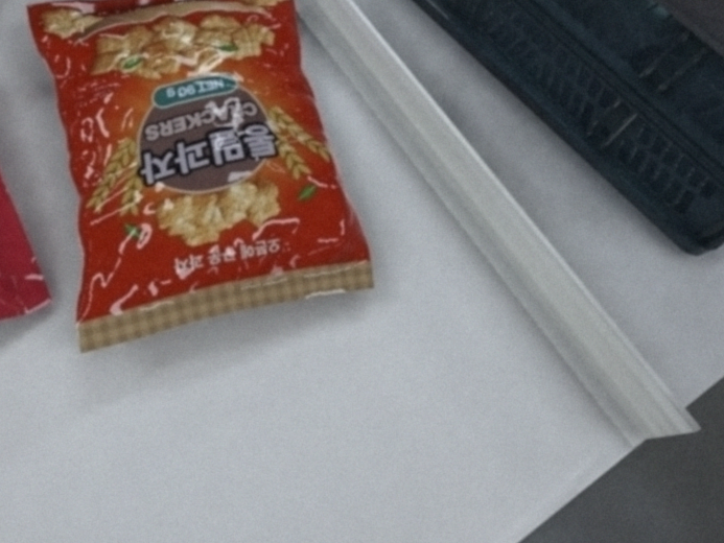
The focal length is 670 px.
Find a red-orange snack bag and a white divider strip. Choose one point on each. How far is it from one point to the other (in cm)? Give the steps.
Red-orange snack bag: pixel (185, 212), depth ≈ 35.3 cm
White divider strip: pixel (508, 240), depth ≈ 38.8 cm
Difference across the image ≈ 18.3 cm
Depth difference = 38.8 − 35.3 = 3.5 cm
Total distance = √(difference across the image² + depth difference²) = √(18.3² + 3.5²) = 18.6 cm
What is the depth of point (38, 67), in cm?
44.3
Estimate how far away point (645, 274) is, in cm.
40.4
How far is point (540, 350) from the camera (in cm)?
38.2
